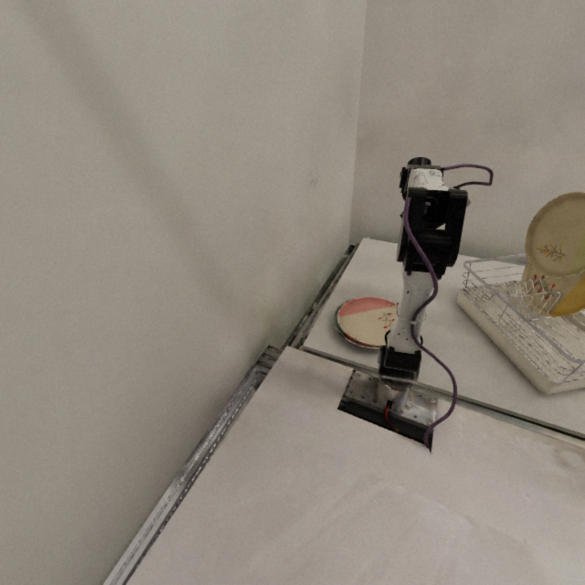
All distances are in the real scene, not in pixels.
Query: What's the spatial distance between the spot at pixel (455, 569) and the spot at pixel (228, 517)? Answer in a sentence.
Result: A string stretched from the spot at pixel (455, 569) to the spot at pixel (228, 517) would measure 385 millimetres.
Query: Say the depth of the cream drip tray at pixel (523, 366). Answer in a sentence.
Result: The z-distance from the camera to the cream drip tray at pixel (523, 366) is 819 millimetres.
Query: Compute the depth of the spot at pixel (458, 522) in camera coordinates. Answer in a sentence.
Result: The distance from the camera to the spot at pixel (458, 522) comes out to 568 millimetres.
Query: How far into the scene is the spot at pixel (228, 517), counting from the camera? Answer in a sentence.
Result: The distance from the camera to the spot at pixel (228, 517) is 582 millimetres.
Query: is the camera less than 1000 millimetres away from the spot at pixel (455, 569)
Result: Yes
Query: How far is the spot at pixel (413, 212) away from the cream drip tray at pixel (523, 366)? Answer in a sentence.
Result: The direct distance between the spot at pixel (413, 212) and the cream drip tray at pixel (523, 366) works out to 580 millimetres.
Query: Let me know the depth of the spot at pixel (413, 212). Answer in a sentence.
Result: In this image, the depth of the spot at pixel (413, 212) is roughly 530 millimetres.
Query: Estimate how far the spot at pixel (359, 526) lies from the spot at pixel (468, 433) in the physical scene. Answer in a sentence.
Result: The spot at pixel (468, 433) and the spot at pixel (359, 526) sit about 312 millimetres from each other.
